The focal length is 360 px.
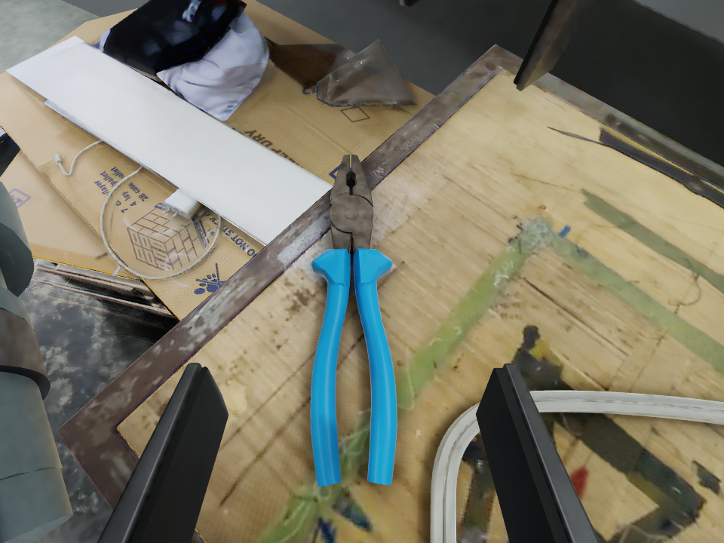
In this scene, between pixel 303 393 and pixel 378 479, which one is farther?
pixel 303 393

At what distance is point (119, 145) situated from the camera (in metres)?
0.553

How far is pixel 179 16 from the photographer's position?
57.1 cm

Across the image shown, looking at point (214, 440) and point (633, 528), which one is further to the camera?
point (633, 528)

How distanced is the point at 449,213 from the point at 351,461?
0.173m

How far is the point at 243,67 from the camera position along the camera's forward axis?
600 millimetres

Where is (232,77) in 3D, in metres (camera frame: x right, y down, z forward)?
(-0.217, -0.325, 0.597)

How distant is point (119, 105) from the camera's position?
1.912ft

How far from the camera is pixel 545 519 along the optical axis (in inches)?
3.17

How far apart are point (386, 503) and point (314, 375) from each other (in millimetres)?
76

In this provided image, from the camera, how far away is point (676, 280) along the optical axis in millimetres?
243

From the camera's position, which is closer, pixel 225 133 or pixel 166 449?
pixel 166 449

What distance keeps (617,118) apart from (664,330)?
0.180 m

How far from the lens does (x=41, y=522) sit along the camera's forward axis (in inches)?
2.38

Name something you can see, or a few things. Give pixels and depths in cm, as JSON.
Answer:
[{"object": "translucent bag", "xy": [352, 78], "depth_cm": 61.0}, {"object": "blue handled pliers", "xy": [352, 210], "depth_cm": 24.5}, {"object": "white phone charger", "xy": [181, 197], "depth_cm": 51.6}, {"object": "long white panel", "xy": [210, 150], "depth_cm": 54.0}]

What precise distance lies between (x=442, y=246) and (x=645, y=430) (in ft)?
0.515

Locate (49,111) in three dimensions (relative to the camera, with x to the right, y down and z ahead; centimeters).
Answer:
(-53.6, -27.5, 61.0)

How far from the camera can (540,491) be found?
8.4 centimetres
